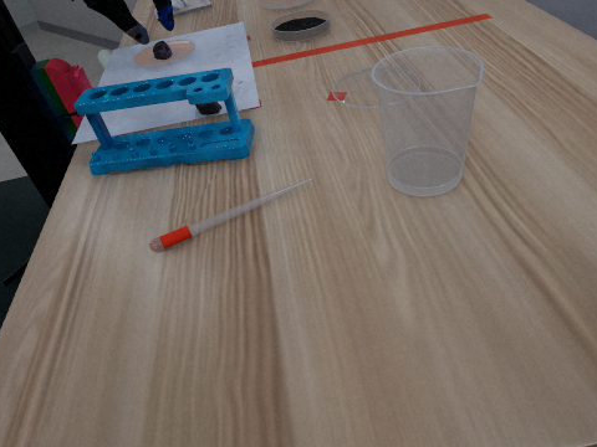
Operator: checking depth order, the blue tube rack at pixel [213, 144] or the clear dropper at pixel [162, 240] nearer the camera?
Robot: The clear dropper.
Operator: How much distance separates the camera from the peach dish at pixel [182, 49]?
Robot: About 70 centimetres.
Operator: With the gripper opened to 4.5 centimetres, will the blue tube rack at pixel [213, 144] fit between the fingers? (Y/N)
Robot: N.
